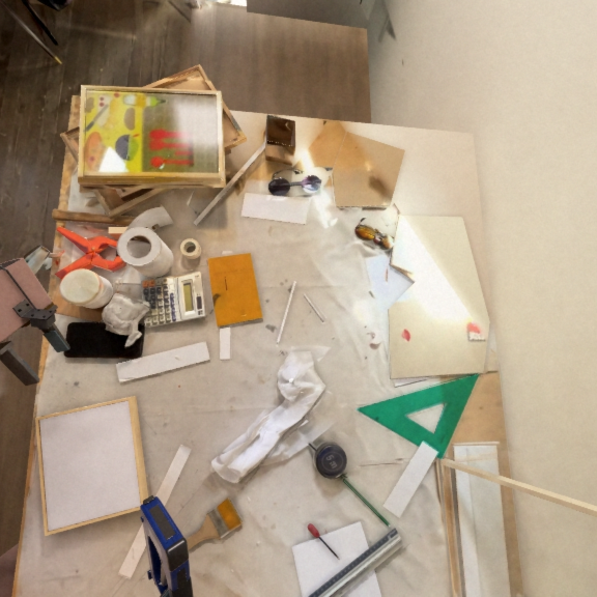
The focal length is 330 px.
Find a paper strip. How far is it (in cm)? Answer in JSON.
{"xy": [415, 465], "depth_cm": 77.6}
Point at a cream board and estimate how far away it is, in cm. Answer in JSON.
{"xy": [452, 333], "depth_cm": 84.6}
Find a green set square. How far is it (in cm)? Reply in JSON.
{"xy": [399, 408], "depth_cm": 79.5}
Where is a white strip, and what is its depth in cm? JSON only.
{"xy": [165, 359], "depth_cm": 73.3}
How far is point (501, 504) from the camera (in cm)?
79.0
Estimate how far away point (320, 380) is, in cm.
76.8
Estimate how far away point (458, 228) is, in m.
0.903
